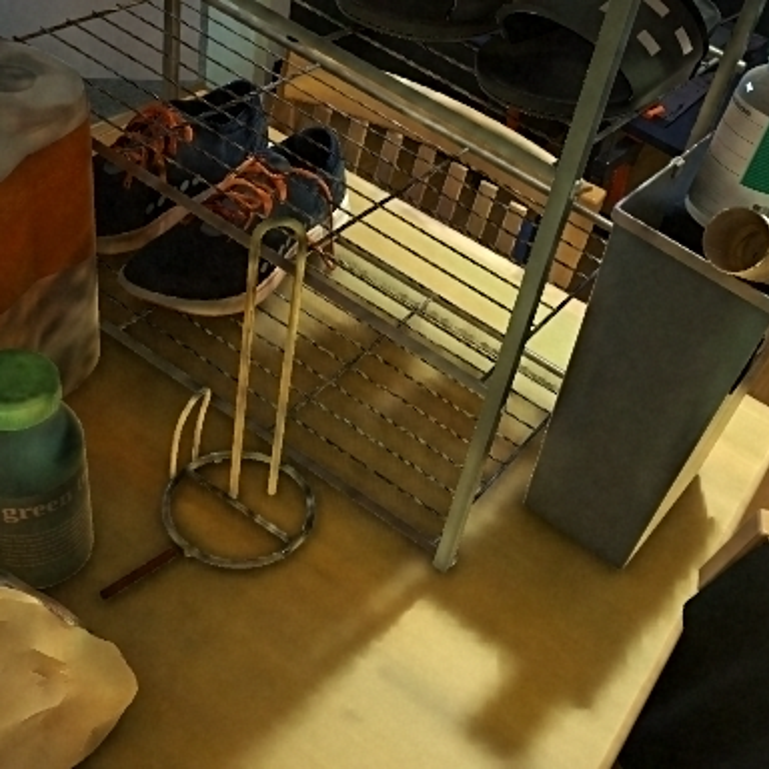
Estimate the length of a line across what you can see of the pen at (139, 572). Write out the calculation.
Physical size ≈ 7.2 cm
Endpoints: (100, 597), (178, 548)
Size in the image = √((178 − 100)² + (597 − 548)²) = 92 px
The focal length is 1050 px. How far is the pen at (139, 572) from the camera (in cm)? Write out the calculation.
Distance from the camera = focal length × physical size / size in the image = 1050 × 7.2 / 92 = 82.2 cm
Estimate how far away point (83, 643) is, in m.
0.69
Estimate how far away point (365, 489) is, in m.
0.99
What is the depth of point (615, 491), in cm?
93.4
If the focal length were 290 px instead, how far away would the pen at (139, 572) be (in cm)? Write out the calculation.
Distance from the camera = focal length × physical size / size in the image = 290 × 7.2 / 92 = 22.7 cm
